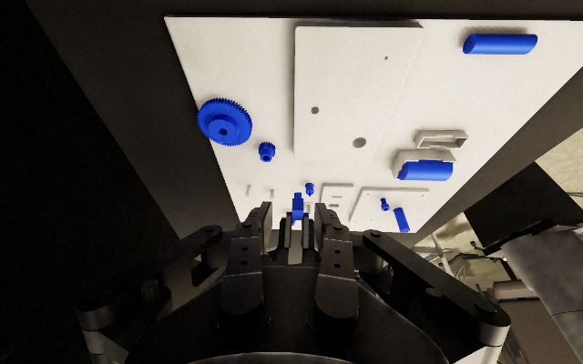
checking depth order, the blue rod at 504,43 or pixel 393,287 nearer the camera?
Pixel 393,287.
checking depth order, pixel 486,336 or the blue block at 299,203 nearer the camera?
Pixel 486,336.
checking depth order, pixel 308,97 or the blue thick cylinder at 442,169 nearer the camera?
Pixel 308,97.
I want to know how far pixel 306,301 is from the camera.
6.8 centimeters.
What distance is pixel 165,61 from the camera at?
21.4 centimeters.
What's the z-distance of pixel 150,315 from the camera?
7.0 centimeters.
